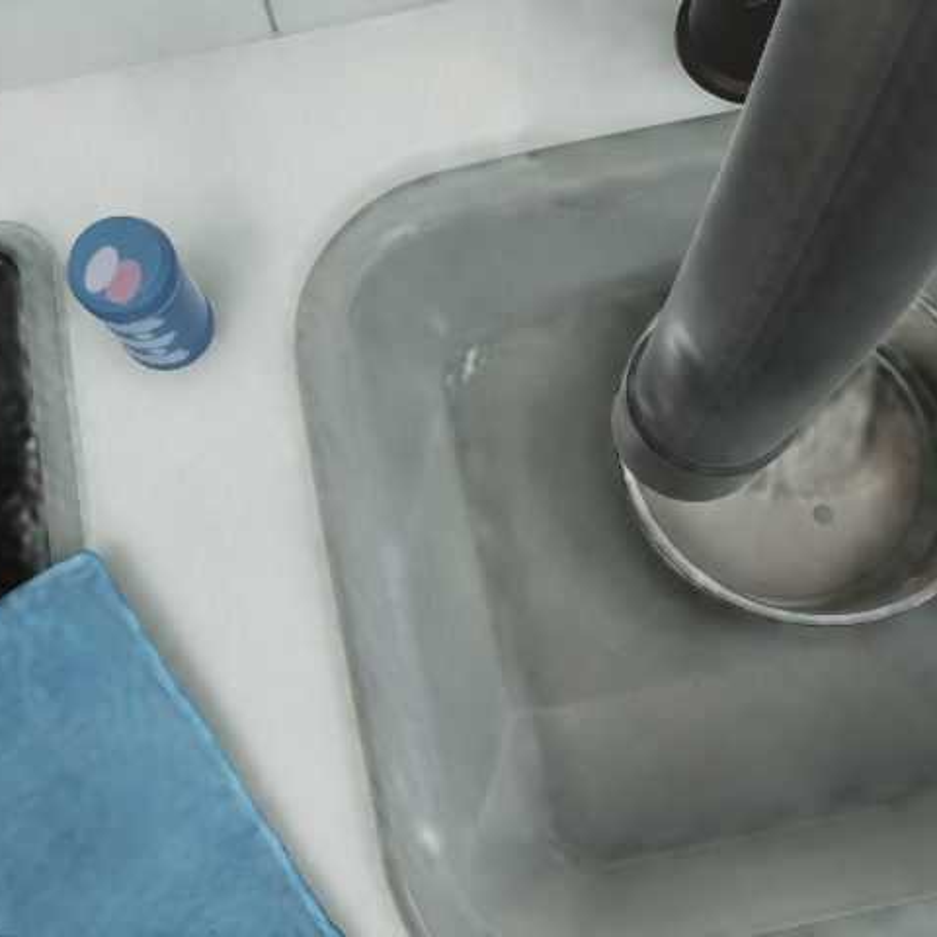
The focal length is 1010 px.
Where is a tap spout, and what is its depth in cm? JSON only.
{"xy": [895, 159], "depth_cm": 7.3}
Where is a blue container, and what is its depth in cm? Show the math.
Location: (166, 330)
Opposite edges: (107, 327), (179, 258)
Apparent size = √((179 − 107)² + (327 − 258)²) = 100 px
Physical size ≈ 2.1 cm
Depth = focal length × physical size ÷ apparent size = 1010 × 2.1 ÷ 100 = 21.2 cm
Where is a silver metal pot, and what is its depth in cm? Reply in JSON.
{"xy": [916, 494], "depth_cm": 28.0}
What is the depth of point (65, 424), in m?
0.224
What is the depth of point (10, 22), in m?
0.228
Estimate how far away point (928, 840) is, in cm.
22.7
